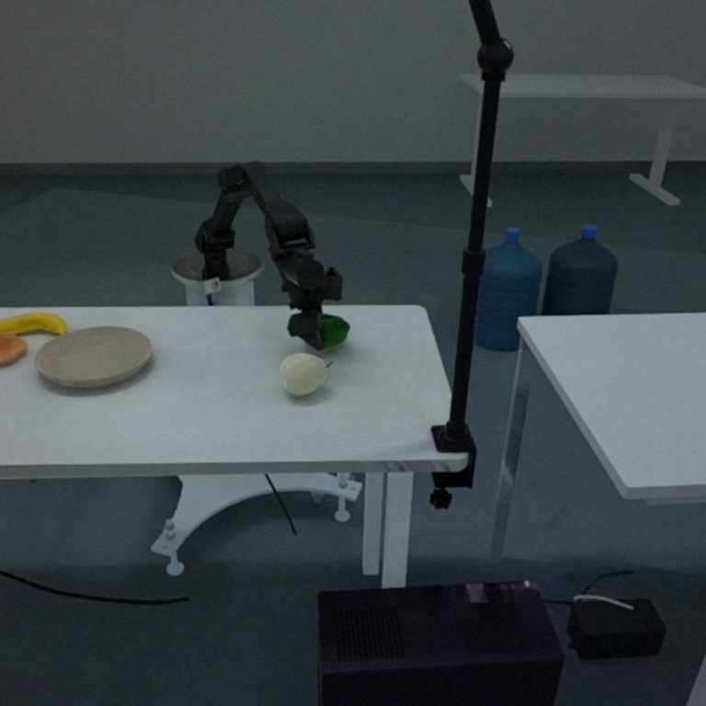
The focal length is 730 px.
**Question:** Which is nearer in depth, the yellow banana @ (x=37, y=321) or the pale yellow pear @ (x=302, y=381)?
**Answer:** The pale yellow pear

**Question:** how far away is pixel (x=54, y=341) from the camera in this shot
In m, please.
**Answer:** 1.45 m

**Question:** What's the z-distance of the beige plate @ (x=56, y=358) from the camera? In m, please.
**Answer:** 1.43 m

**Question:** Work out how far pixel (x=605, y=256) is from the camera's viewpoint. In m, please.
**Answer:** 2.97 m

